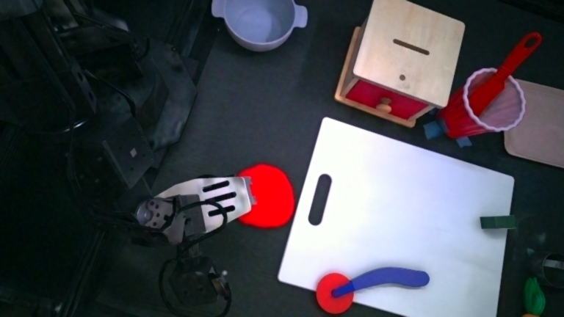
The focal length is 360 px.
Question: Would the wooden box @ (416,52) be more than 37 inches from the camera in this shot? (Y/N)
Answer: N

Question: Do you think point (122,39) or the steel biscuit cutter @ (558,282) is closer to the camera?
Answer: Point (122,39) sits closer.

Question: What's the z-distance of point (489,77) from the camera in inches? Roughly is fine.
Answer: That's 22 inches.

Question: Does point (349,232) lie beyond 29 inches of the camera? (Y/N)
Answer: N

